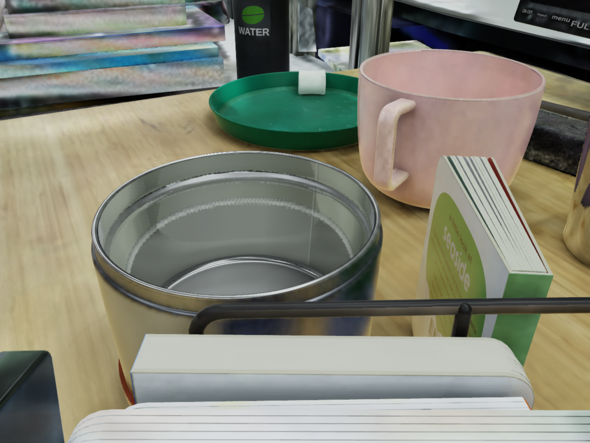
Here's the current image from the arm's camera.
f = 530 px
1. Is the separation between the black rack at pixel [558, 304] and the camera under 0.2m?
yes
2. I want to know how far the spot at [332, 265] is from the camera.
roughly 0.261m
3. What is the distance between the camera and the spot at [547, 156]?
roughly 0.441m
